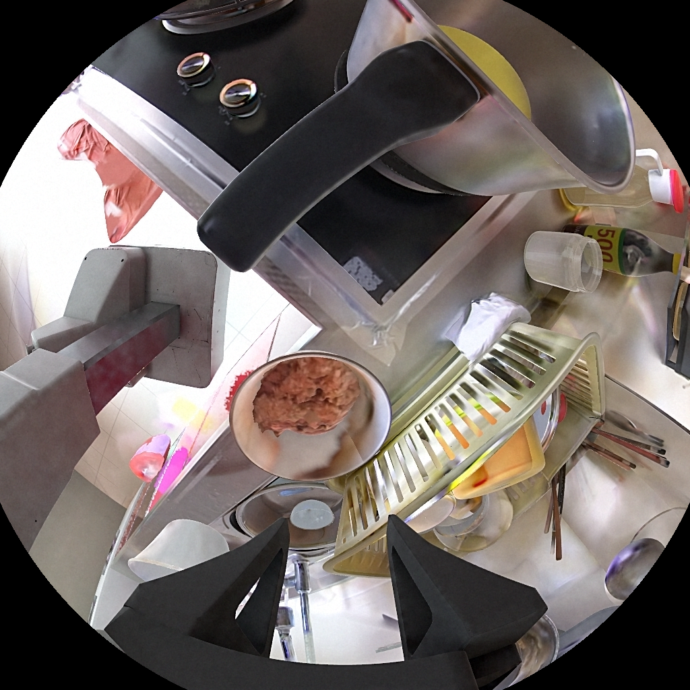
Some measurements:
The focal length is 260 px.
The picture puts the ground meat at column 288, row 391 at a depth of 31.4cm.
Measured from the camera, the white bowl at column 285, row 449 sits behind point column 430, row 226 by 5.7cm.
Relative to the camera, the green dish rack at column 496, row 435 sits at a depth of 21.0cm.
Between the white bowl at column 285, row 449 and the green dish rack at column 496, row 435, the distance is 27.9cm.
